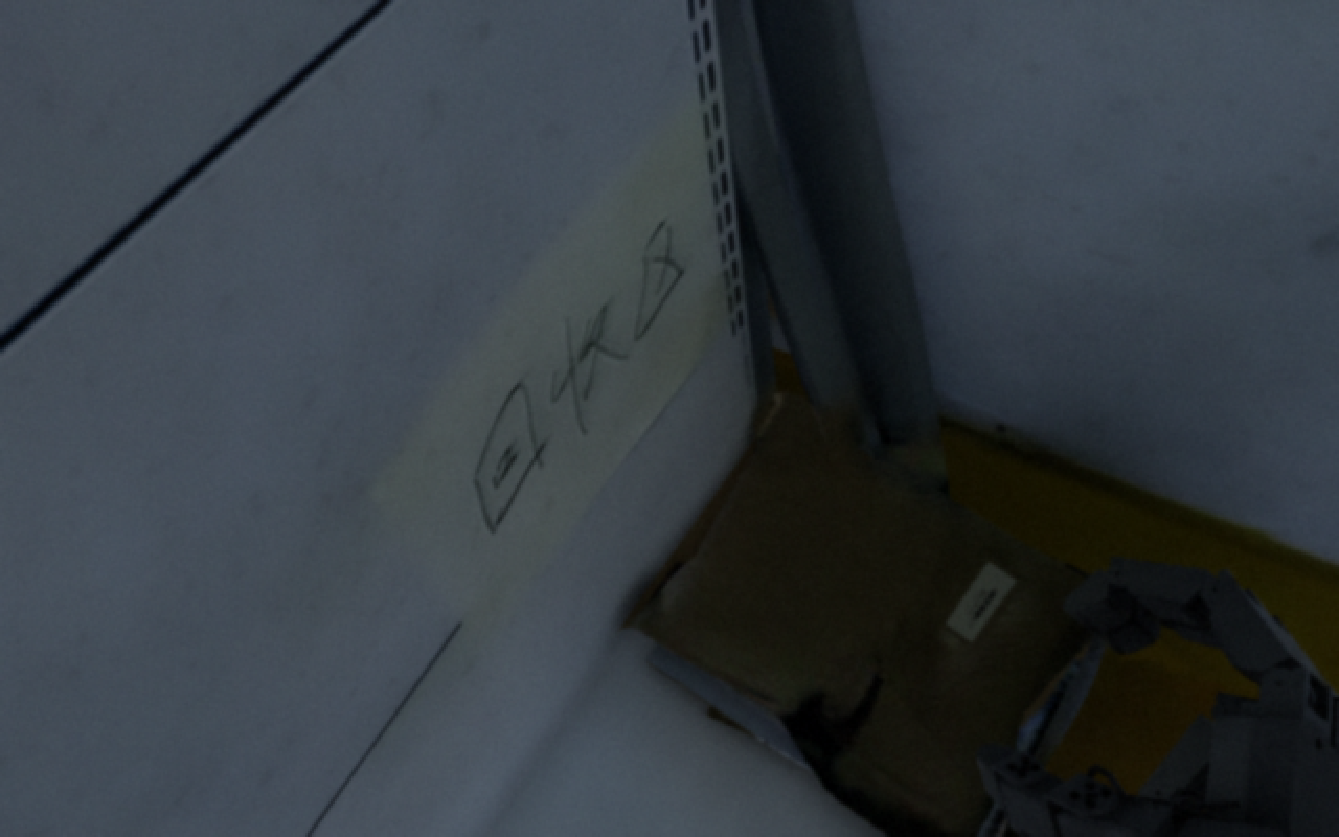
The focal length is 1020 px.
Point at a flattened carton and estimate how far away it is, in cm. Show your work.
Location: (704, 681)
Opposite edges: (653, 650), (801, 752)
Size in the image = sqrt((801 - 653)^2 + (752 - 650)^2) = 180 px
True size: about 12.5 cm
Depth = focal length * true size / size in the image = 1020 * 12.5 / 180 = 70.8 cm
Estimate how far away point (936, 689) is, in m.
0.68
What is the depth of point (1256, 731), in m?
0.42
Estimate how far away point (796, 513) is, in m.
0.77
